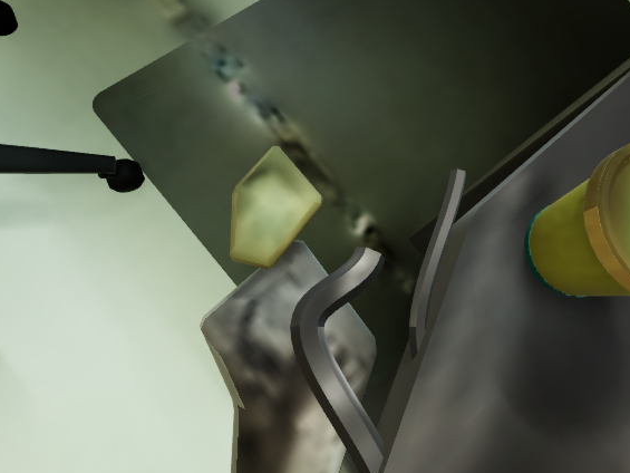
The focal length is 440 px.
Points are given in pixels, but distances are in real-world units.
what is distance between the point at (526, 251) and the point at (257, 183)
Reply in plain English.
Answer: It comes to 157mm.
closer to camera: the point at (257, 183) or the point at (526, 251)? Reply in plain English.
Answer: The point at (526, 251), I think.
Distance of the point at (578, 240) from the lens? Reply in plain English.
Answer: It's about 156mm away.
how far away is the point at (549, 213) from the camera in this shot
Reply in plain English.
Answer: It's roughly 182mm from the lens.
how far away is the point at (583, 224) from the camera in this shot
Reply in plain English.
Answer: Approximately 152mm.
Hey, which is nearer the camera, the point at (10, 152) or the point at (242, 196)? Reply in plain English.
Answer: The point at (242, 196), by the look of it.
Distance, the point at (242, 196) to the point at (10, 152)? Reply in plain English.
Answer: The distance is about 563mm.
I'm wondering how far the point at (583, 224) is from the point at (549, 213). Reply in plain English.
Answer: Close to 30mm.
